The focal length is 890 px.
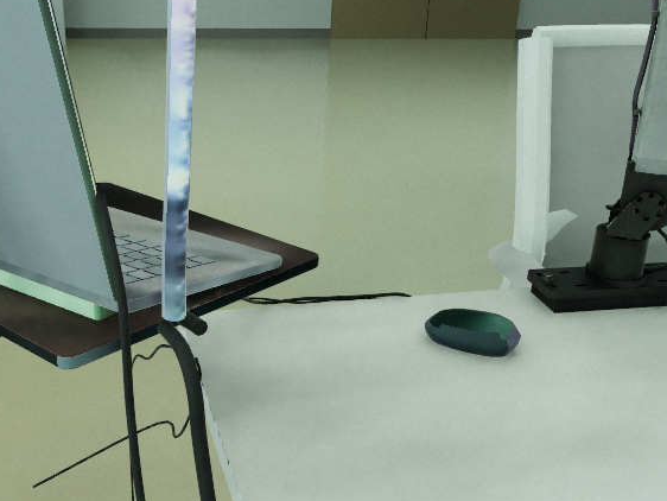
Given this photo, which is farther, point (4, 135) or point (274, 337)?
point (274, 337)

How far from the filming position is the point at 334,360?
91.7 centimetres

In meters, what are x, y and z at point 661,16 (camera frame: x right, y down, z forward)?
(0.343, -0.244, 0.976)

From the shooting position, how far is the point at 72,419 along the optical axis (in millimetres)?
2096

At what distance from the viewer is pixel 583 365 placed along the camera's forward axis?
36.96 inches

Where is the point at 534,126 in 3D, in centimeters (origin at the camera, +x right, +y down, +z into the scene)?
(30.8, -18.8, 140.8)

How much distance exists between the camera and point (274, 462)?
739mm

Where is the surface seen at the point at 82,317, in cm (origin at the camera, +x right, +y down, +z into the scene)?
(-18.9, 5.1, 66.4)

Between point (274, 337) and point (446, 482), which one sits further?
point (274, 337)

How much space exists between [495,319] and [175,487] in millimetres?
1141

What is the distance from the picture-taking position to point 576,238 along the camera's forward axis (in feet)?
4.858

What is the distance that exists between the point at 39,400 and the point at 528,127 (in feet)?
4.576

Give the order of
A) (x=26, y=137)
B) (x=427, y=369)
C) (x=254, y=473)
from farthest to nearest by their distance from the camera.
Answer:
1. (x=427, y=369)
2. (x=254, y=473)
3. (x=26, y=137)

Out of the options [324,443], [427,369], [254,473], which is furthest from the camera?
[427,369]

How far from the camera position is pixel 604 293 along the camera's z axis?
106.3 centimetres

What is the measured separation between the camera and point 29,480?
1.864 metres

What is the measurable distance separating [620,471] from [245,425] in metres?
0.327

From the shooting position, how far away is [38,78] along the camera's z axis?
1.740ft

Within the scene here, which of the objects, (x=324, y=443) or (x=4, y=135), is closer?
(x=4, y=135)

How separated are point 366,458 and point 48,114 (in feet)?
1.280

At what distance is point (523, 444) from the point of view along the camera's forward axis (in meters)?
0.789

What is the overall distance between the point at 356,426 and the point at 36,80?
0.422 meters

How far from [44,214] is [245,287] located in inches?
7.57
